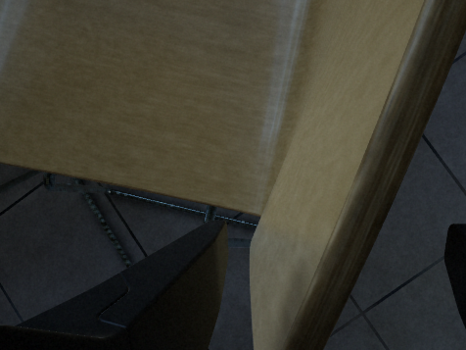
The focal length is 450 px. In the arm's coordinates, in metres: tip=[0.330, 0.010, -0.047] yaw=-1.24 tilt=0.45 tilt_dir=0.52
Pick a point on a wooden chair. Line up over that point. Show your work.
Wooden chair: pixel (155, 98)
Where the gripper would land: (337, 238)
Error right in the image: about -0.201 m
Error up in the image: about 0.122 m
Image right, in the arm's axes = (cos(yaw), sin(yaw)) = (cos(-1.24), sin(-1.24)) = (0.325, -0.946)
Image up, in the arm's axes = (-sin(yaw), cos(yaw)) = (0.946, 0.325)
Move = error right * image right + error up * image up = -0.201 * (0.325, -0.946) + 0.122 * (0.946, 0.325) = (0.050, 0.230) m
Goal = tip + move = (0.330, 0.010) + (0.050, 0.230) = (0.380, 0.240) m
Distance to move = sqrt(0.050^2 + 0.230^2) = 0.235 m
Lined up before moving (within 0.02 m)? 0.235 >= 0.02, so no
